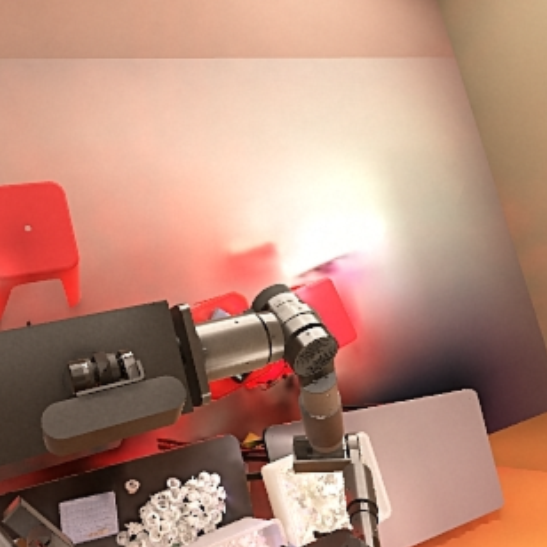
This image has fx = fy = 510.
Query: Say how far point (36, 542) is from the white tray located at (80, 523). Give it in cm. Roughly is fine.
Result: Approx. 34 cm.
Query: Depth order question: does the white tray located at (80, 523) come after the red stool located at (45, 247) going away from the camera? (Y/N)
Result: N.
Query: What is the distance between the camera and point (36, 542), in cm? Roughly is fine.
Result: Approx. 80 cm.
